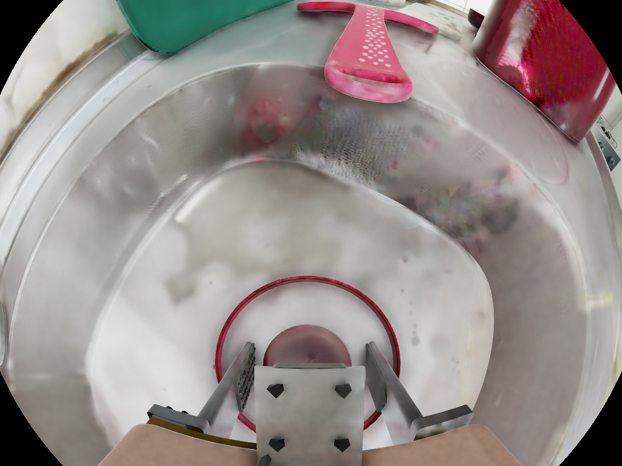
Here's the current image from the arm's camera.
Depth check: which is nearer the camera, the spot at <381, 187> or the red utensil seen at <386, 80>? -> The red utensil seen at <386, 80>.
hey which is further back, the spot at <463, 279> or the spot at <455, 146> -> The spot at <463, 279>.
quick check: the spot at <215, 99> or the spot at <232, 124> closer to cam? -> The spot at <215, 99>.
Estimate the real-world distance between the spot at <381, 187> and the red utensil seen at <386, 80>. -> 9.4 cm.
Measure how far the spot at <264, 143> and the spot at <455, 146> are from each other. -> 15.0 cm.
Guess how far the spot at <264, 143> is from the lens. -> 19.0 cm.
Measure the straight-line distance from the spot at <232, 124> to the spot at <463, 279>. -> 22.8 cm.
Report the depth value at the spot at <337, 219>. -> 18.3 cm.
